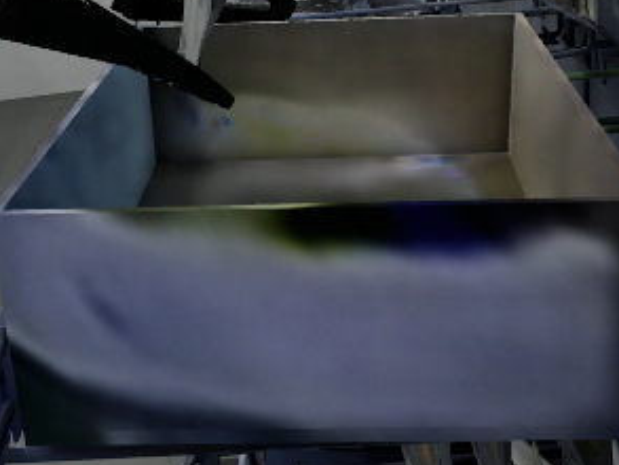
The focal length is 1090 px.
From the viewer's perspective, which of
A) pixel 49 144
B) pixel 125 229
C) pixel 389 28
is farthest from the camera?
pixel 389 28

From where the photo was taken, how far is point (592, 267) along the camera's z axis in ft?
0.935

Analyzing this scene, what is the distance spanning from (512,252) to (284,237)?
2.30 inches

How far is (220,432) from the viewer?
1.004 feet

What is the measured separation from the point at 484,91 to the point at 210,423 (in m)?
0.249

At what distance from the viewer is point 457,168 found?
19.38 inches

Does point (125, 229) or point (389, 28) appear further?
point (389, 28)

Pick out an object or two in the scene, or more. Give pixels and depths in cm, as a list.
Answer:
- open box (417, 218): 28.0 cm

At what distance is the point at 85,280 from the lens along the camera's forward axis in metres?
0.287

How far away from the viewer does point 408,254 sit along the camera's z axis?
284mm

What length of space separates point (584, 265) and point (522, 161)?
7.31 inches

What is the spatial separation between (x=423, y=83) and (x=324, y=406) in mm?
230

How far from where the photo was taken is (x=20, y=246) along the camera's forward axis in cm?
28.3

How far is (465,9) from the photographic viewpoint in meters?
1.859

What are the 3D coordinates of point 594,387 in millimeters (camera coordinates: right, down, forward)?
(77, 42, 299)

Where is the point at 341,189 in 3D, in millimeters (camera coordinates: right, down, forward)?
(13, -19, 473)

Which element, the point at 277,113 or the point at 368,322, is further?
the point at 277,113

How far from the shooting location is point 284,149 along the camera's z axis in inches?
20.02
